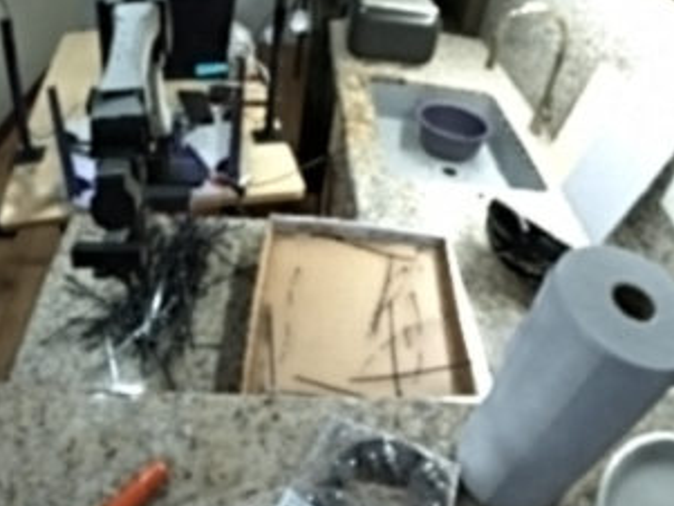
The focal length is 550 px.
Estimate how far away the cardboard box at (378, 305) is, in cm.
91.0
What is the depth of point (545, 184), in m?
1.30
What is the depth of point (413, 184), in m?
1.18
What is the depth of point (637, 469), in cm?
61.5
